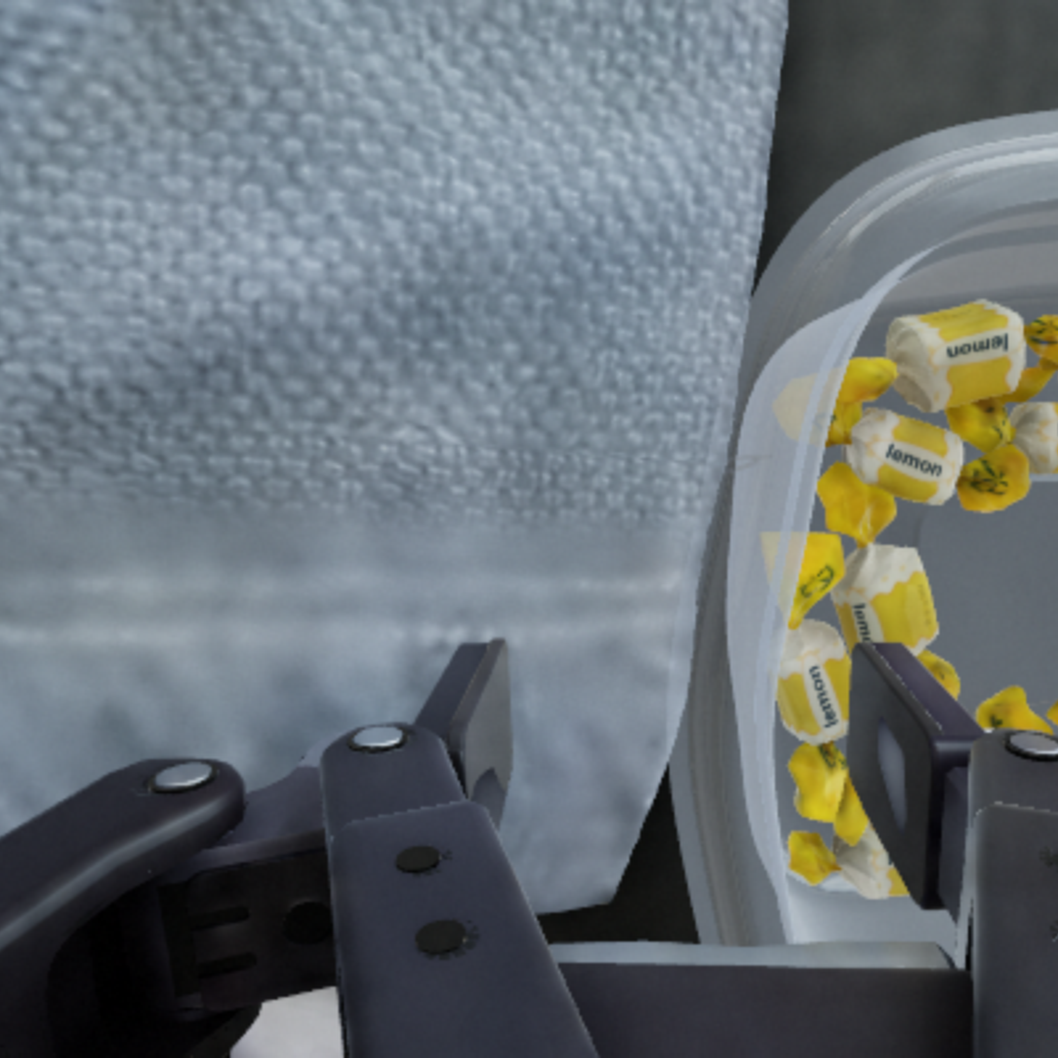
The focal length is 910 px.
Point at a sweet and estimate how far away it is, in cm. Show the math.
Location: (876, 453)
Edges: (916, 502), (937, 425)
Size in pixels = sqrt((937 - 916)^2 + (502 - 425)^2) = 80 px
True size ≈ 1.5 cm
Distance from the camera = focal length * true size / size in pixels = 910 * 1.5 / 80 = 17.1 cm
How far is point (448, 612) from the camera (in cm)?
16.4
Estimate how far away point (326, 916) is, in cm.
8.6
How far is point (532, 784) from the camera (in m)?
0.172
